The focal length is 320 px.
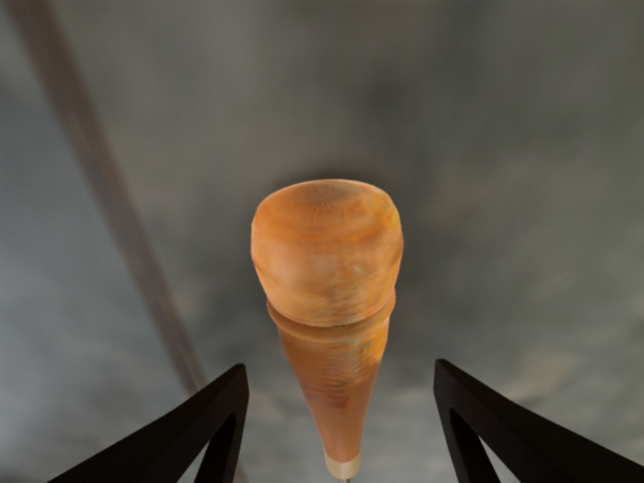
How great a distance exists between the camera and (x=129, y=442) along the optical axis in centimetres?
6.3

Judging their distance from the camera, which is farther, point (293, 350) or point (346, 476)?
point (346, 476)

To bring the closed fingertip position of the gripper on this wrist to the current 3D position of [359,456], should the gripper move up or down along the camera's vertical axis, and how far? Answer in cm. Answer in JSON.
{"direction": "down", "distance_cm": 4.4}

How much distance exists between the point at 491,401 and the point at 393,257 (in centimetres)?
4.1

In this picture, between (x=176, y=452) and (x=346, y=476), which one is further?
(x=346, y=476)

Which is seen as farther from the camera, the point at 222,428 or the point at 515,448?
the point at 222,428

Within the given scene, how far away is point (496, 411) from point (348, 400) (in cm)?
4.1

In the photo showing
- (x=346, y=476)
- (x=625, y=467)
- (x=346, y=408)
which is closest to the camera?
(x=625, y=467)

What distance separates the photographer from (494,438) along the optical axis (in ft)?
0.23

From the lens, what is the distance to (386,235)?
67 millimetres

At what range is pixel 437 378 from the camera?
10.5 centimetres

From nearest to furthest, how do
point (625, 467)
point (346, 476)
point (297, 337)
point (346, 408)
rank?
1. point (625, 467)
2. point (297, 337)
3. point (346, 408)
4. point (346, 476)

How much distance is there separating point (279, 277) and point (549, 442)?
5.9cm

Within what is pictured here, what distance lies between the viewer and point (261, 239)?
0.07 m

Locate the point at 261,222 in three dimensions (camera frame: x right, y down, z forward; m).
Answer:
(-0.013, -0.004, 0.070)

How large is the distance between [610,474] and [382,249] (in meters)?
0.05

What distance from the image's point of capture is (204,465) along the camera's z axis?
8.9 centimetres

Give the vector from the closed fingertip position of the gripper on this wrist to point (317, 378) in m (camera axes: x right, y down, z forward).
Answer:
(-0.007, -0.009, -0.024)

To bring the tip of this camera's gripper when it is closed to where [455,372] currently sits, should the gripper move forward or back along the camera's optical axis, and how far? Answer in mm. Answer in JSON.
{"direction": "back", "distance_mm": 18}

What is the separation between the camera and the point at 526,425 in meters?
0.06

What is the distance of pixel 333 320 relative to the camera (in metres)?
0.07

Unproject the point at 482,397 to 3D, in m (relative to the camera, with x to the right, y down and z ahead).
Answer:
(0.038, 0.037, 0.076)

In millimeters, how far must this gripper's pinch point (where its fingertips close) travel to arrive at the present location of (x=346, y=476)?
58

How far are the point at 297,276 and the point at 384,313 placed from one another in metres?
0.03

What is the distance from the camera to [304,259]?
63 millimetres

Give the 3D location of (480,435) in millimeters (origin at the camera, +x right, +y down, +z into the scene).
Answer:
(38, 46, 76)
